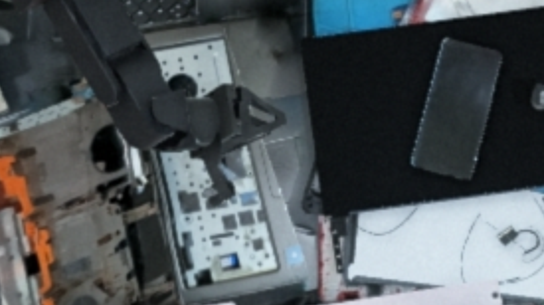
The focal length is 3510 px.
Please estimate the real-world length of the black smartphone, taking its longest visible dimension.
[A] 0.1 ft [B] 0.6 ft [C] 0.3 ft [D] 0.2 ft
[B] 0.6 ft
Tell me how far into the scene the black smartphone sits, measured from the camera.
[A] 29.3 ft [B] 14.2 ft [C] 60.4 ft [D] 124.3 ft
[B] 14.2 ft
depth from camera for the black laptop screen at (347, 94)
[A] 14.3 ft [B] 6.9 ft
[A] 14.3 ft
